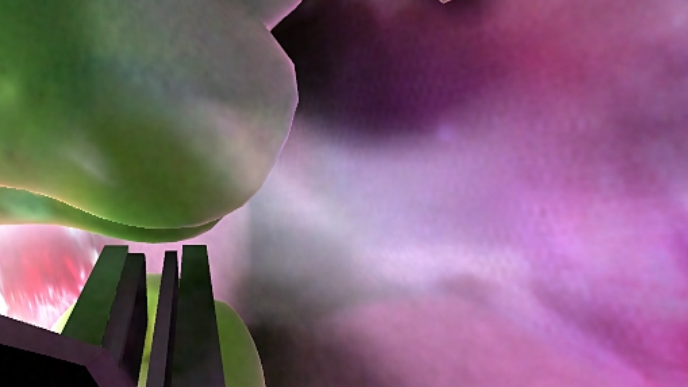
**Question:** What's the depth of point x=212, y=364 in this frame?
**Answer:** About 2.5 in from the camera.

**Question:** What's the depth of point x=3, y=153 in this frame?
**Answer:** About 2.5 in from the camera.

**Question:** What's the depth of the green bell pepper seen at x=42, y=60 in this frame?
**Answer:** About 2.3 in from the camera.

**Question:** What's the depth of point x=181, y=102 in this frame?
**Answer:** About 2.7 in from the camera.

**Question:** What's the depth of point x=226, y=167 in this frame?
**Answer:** About 3.1 in from the camera.

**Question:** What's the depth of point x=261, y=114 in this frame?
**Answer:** About 3.2 in from the camera.

